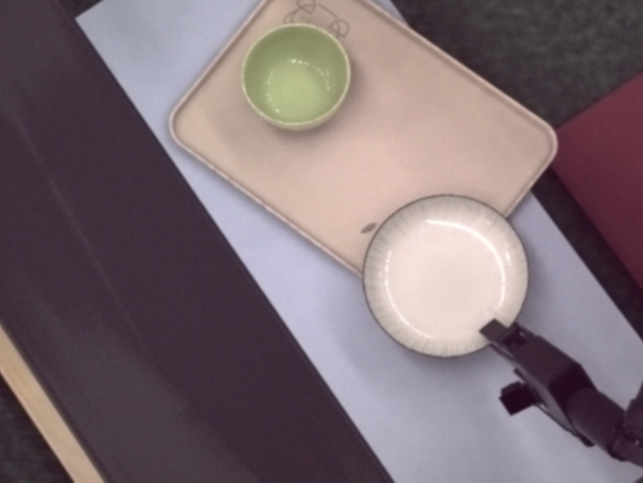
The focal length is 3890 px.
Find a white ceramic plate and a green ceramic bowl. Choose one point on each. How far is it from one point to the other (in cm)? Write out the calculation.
White ceramic plate: pixel (467, 253), depth: about 428.0 cm
Green ceramic bowl: pixel (316, 71), depth: about 439.4 cm
Gap across the image: about 26.4 cm
Depth gap = 439.4 - 428.0 = 11.4 cm
Distance = sqrt(gap across the image^2 + depth gap^2) = sqrt(26.4^2 + 11.4^2) = 28.8 cm
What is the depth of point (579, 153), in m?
4.98
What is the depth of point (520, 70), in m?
5.05
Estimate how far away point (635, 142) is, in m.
4.98
